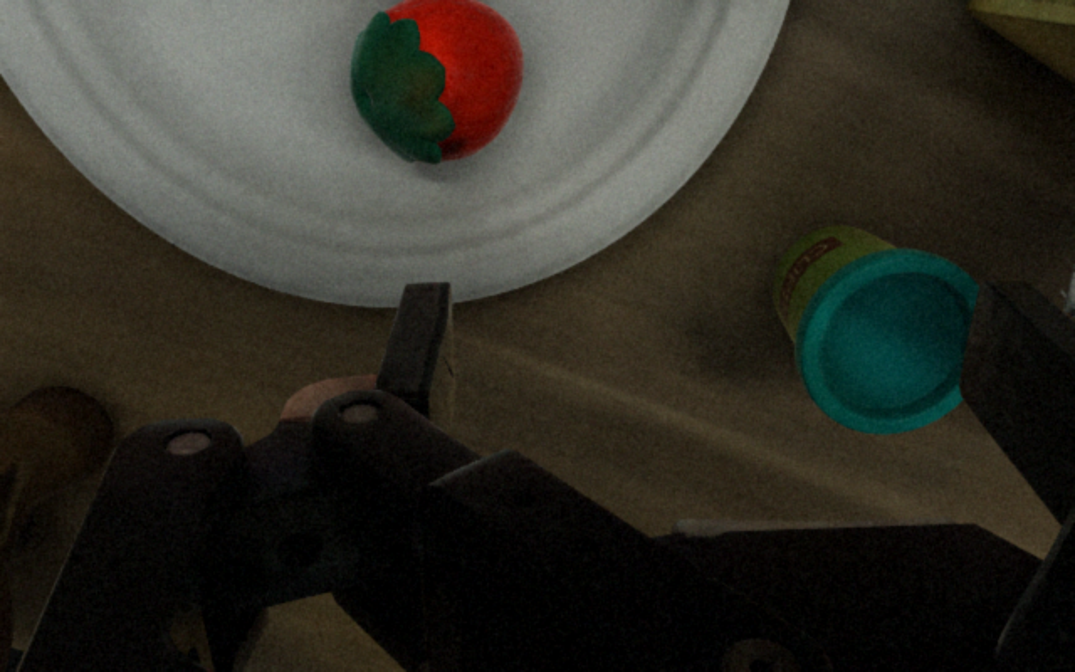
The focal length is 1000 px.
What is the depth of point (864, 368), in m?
0.271
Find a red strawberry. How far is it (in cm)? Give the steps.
Pixel: (405, 86)
Opposite edges: (349, 82), (522, 82)
Apparent size = 522 - 349 = 173 px
Actual size ≈ 4.4 cm
Distance = focal length × actual size / apparent size = 1000 × 4.4 / 173 = 25.4 cm
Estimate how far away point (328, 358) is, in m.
0.316
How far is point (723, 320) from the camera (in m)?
0.317
